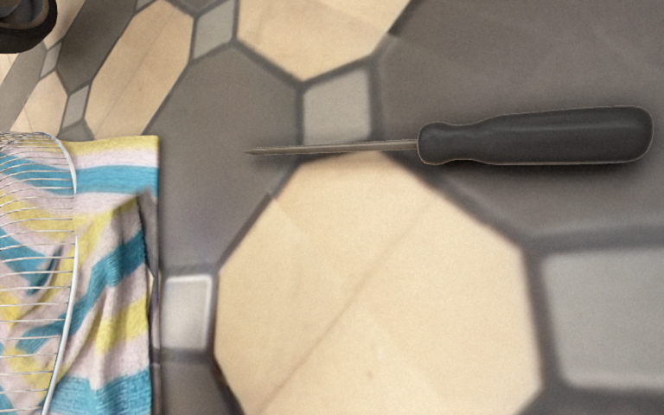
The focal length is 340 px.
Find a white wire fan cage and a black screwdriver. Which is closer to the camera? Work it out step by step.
White wire fan cage: at (64, 339), depth ≈ 23.9 cm
Black screwdriver: at (510, 147), depth ≈ 11.9 cm
Comparison: 11.9 < 23.9
Answer: black screwdriver
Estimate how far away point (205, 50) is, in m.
0.26
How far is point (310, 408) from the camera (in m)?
0.15
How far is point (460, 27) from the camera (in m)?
0.16
